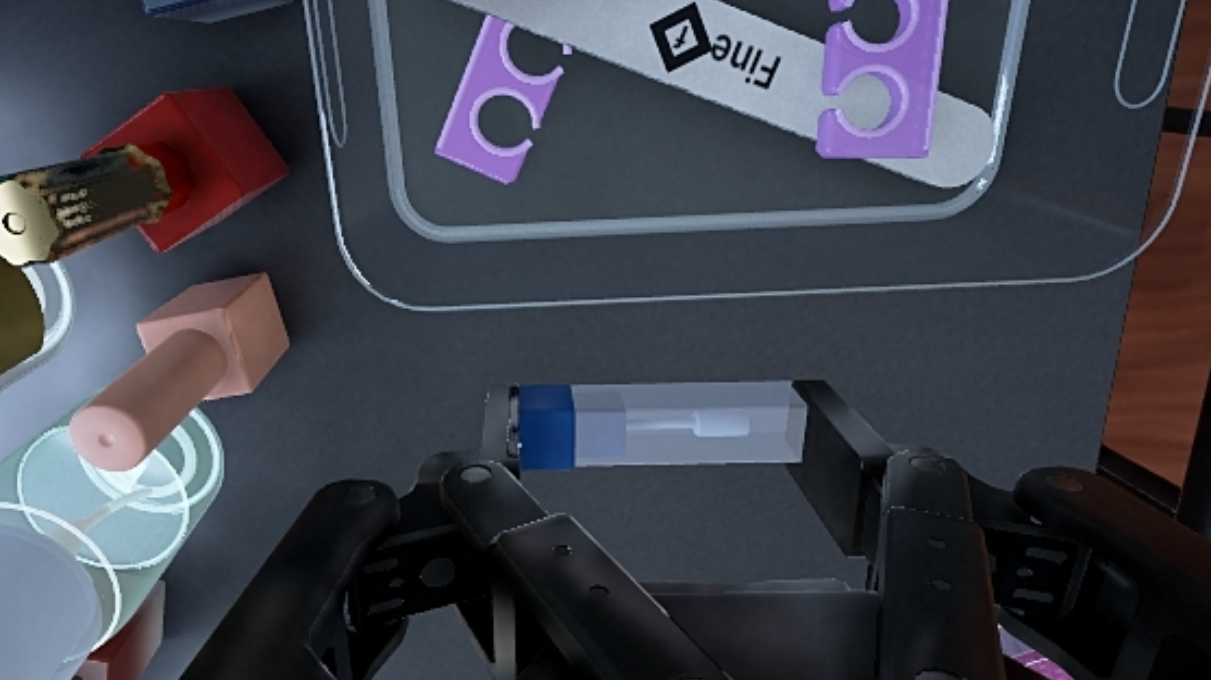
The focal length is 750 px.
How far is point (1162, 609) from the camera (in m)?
0.099
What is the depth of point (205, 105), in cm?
19.1
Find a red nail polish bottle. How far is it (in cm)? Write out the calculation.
Location: (207, 120)
Edges: (144, 106), (225, 216)
Span in pixels = sqrt((225 - 144)^2 + (216 - 106)^2) = 137 px
Actual span ≈ 3.3 cm
Depth = focal length * actual span / span in pixels = 750 * 3.3 / 137 = 18.1 cm
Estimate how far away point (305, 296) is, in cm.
23.8
